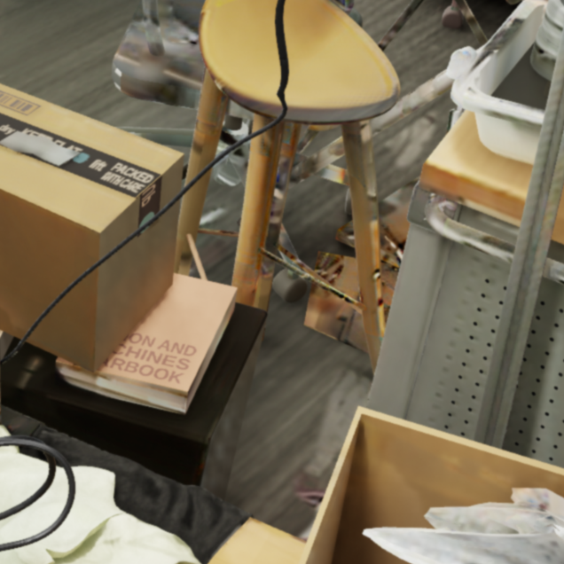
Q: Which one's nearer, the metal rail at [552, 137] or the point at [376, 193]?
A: The metal rail at [552, 137]
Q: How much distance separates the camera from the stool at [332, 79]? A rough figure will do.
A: Roughly 2.1 m
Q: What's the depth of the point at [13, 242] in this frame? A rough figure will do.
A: Roughly 1.8 m
